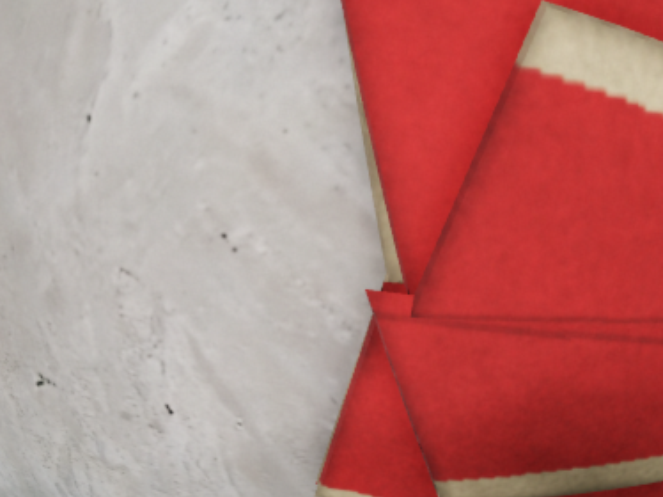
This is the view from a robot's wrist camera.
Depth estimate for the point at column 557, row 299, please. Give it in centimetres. Approximately 10.9 centimetres.
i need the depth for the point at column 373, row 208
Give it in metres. Approximately 0.124 metres.
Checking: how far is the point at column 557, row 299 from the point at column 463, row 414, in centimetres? Approximately 4.2 centimetres.
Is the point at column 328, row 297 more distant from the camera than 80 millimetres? Yes.
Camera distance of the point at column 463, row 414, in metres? Approximately 0.128 metres.
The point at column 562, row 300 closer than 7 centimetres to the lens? No.
